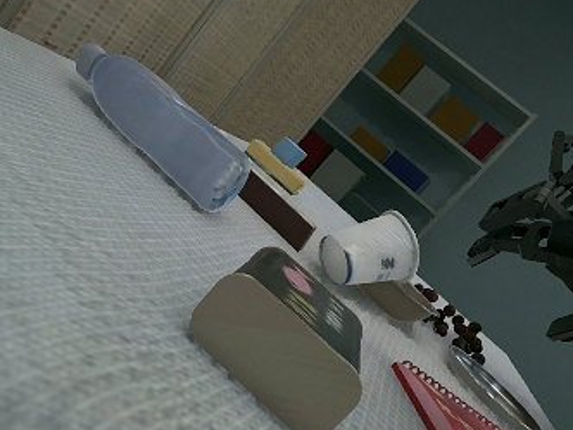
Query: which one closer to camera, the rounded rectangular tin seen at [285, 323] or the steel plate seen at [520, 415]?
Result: The rounded rectangular tin.
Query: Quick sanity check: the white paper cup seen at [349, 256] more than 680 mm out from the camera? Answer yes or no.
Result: No.
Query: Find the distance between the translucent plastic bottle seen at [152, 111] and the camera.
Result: 440 mm.
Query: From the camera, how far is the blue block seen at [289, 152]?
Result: 921 mm.
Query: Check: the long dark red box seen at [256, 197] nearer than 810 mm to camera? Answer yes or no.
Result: Yes.
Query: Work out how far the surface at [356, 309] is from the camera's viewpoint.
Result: 553 mm.
